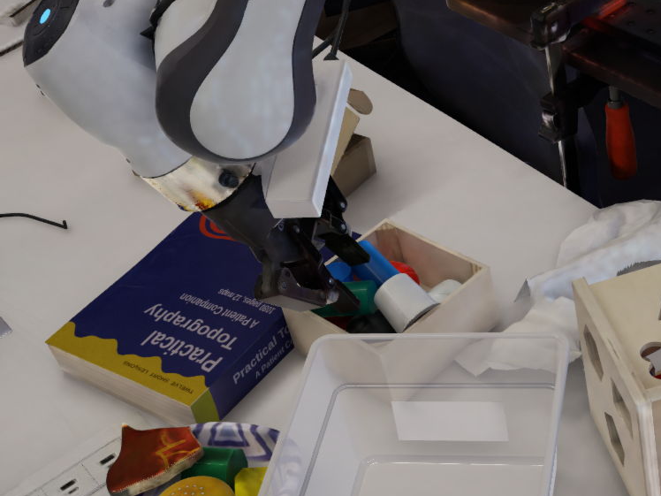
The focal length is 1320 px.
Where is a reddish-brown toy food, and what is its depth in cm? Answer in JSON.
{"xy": [169, 448], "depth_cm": 104.1}
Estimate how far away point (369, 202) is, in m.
1.342
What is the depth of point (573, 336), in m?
1.091
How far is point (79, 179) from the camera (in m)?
1.470
